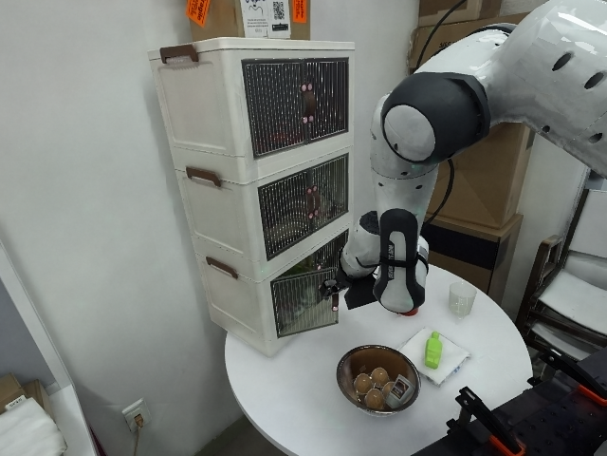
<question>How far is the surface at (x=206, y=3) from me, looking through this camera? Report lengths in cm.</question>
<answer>Roughly 73.6 cm</answer>
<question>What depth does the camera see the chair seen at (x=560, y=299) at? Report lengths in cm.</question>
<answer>Roughly 134.8 cm</answer>
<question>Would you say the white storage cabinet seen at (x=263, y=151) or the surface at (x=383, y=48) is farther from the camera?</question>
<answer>The surface at (x=383, y=48)</answer>
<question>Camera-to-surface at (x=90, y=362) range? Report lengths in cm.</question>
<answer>Roughly 97.0 cm</answer>
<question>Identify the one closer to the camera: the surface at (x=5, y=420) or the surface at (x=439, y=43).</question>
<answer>The surface at (x=5, y=420)</answer>
